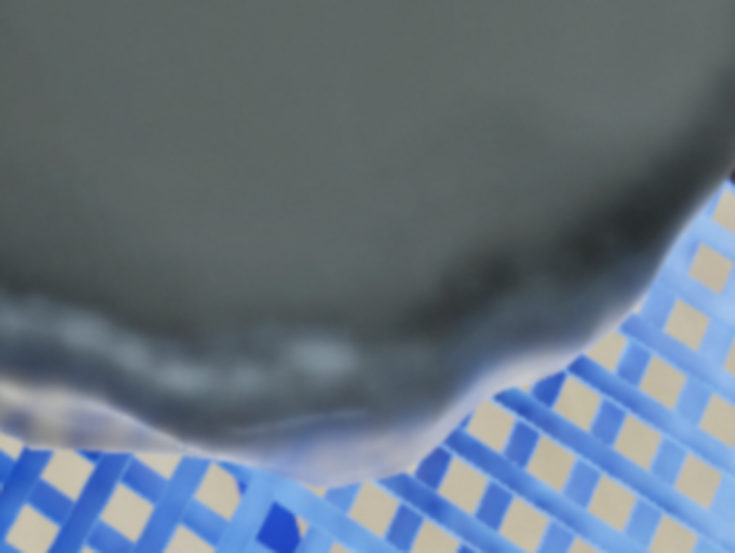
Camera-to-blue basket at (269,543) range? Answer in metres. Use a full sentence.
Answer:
The z-distance from the camera to the blue basket at (269,543) is 0.16 m.
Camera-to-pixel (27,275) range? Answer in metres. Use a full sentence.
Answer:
Seen from the camera, pixel (27,275) lies at a depth of 0.10 m.
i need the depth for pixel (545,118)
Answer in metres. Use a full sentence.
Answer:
The range from the camera to pixel (545,118) is 0.10 m.
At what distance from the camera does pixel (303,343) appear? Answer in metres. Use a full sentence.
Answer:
From the viewpoint of this photo, pixel (303,343) is 0.10 m away.
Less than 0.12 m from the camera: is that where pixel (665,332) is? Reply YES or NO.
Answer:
NO.
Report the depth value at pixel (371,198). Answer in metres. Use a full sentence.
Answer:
From the lens, pixel (371,198) is about 0.10 m away.
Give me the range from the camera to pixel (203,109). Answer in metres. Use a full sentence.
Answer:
In camera coordinates, pixel (203,109) has a depth of 0.10 m.
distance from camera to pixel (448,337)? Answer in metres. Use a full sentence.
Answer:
Pixel (448,337) has a depth from the camera of 0.10 m.
